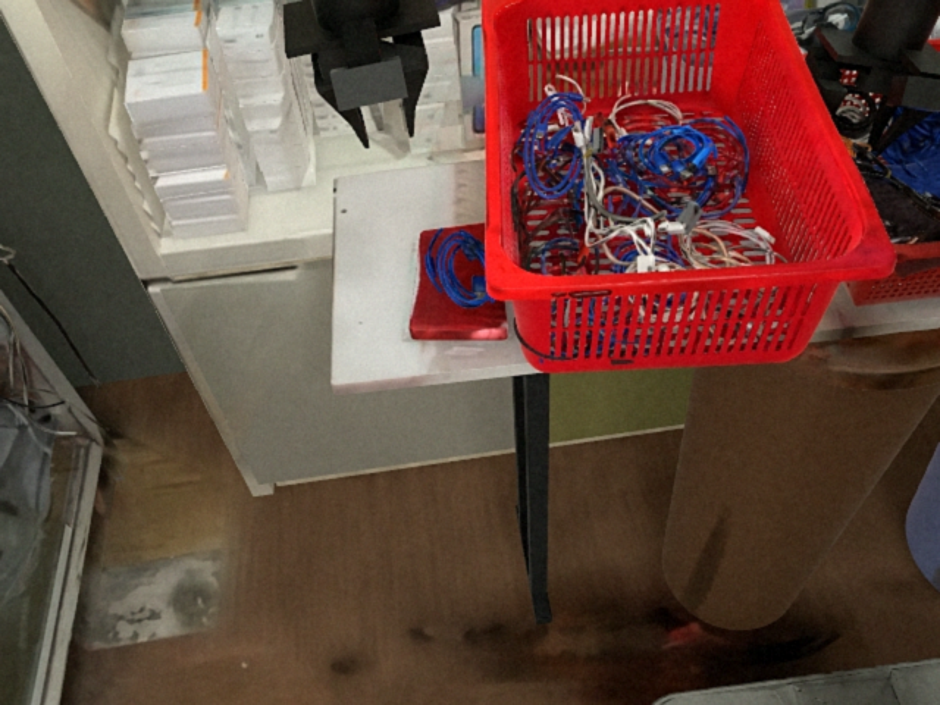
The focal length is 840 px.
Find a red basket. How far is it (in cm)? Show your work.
Pixel: (536, 293)
Edges: (486, 187), (864, 182)
Span in pixels = √((864 − 486)² + (187 − 182)²) = 378 px
Real span ≈ 28.4 cm
Distance from the camera = focal length × real span / span in pixels = 840 × 28.4 / 378 = 63.1 cm
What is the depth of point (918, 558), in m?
1.321
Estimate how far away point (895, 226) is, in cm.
68.1
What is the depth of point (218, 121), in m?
0.947
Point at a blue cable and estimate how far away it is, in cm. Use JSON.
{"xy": [538, 135], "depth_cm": 80.2}
